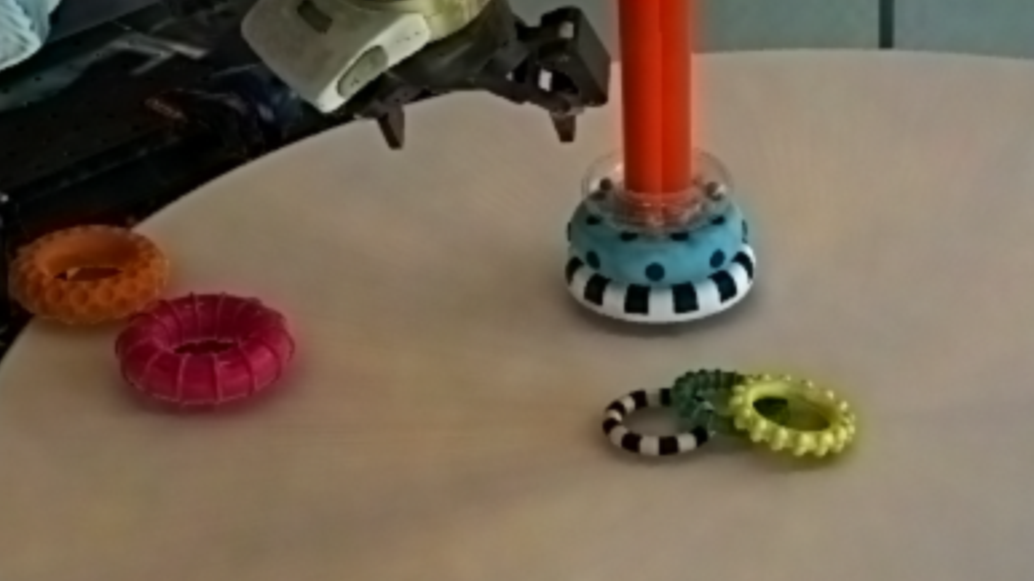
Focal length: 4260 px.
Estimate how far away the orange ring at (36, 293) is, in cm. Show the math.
Physical size ≈ 8.9 cm
Opposite edges: (8, 274), (168, 274)
Size in the image = 168 - 8 = 160 px
Distance from the camera = focal length * physical size / size in the image = 4260 * 8.9 / 160 = 237.0 cm
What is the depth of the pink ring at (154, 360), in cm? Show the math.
Physical size ≈ 9.7 cm
Opposite edges: (115, 348), (294, 348)
Size in the image = 294 - 115 = 179 px
Distance from the camera = focal length * physical size / size in the image = 4260 * 9.7 / 179 = 230.8 cm
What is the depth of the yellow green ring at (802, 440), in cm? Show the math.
Physical size ≈ 6.7 cm
Opposite edges: (728, 399), (854, 430)
Size in the image = sqrt((854 - 728)^2 + (430 - 399)^2) = 130 px
Distance from the camera = focal length * physical size / size in the image = 4260 * 6.7 / 130 = 219.6 cm
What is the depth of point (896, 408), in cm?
226.1
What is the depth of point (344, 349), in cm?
233.3
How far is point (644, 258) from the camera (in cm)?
232.0
